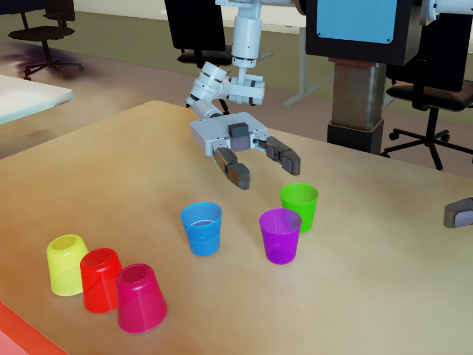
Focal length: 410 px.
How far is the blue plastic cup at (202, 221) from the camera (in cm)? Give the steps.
Actual size ≈ 10.2 cm
Edge pixels: (197, 202), (213, 253)
Size in the image = √((213 - 197)² + (253 - 202)²) = 53 px
Depth = focal length · actual size / size in the image = 410 · 10.2 / 53 = 78.9 cm
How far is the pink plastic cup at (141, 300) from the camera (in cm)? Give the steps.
Actual size ≈ 10.4 cm
Edge pixels: (139, 263), (143, 332)
Size in the image = √((143 - 139)² + (332 - 263)²) = 69 px
Depth = focal length · actual size / size in the image = 410 · 10.4 / 69 = 61.8 cm
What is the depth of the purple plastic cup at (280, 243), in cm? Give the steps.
Actual size ≈ 10.4 cm
Edge pixels: (280, 208), (280, 264)
Size in the image = 264 - 208 = 56 px
Depth = focal length · actual size / size in the image = 410 · 10.4 / 56 = 76.1 cm
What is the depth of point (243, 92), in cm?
141.0
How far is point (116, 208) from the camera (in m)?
0.937
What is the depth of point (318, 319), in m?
0.653
